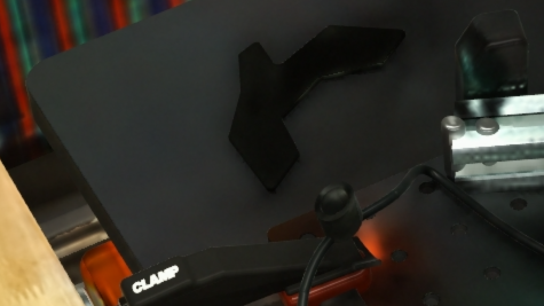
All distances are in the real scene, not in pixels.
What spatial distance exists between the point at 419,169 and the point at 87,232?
1.024m

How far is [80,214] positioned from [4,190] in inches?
37.68

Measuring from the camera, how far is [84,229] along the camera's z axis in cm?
206.9

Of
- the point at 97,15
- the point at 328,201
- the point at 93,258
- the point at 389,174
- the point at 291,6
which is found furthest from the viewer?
the point at 93,258

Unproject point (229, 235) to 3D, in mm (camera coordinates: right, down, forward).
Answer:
(-16, 32, 1086)

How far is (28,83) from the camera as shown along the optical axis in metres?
1.158

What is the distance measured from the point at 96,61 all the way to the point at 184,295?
17.8cm

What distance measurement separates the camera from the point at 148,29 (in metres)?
1.173

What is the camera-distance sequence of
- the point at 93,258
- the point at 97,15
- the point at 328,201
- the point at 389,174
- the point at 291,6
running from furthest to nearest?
the point at 93,258 > the point at 97,15 > the point at 291,6 > the point at 389,174 > the point at 328,201

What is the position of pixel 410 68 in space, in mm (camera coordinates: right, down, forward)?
(56, -34, 1141)

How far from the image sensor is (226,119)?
3.710 feet

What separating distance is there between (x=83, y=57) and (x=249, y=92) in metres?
0.076

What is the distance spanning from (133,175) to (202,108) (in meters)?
0.044

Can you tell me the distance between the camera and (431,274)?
1.047 m

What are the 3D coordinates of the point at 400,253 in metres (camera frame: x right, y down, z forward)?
(0.048, 0.038, 1.058)

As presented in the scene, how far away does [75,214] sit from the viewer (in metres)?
2.079

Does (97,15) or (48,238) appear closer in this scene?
(97,15)

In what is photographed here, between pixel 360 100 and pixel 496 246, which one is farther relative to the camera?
pixel 360 100

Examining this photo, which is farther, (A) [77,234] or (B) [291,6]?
(A) [77,234]

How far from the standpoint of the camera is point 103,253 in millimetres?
2044

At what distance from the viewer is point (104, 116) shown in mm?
1139

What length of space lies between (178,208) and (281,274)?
3.42 inches

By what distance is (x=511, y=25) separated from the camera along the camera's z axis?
1.072 m
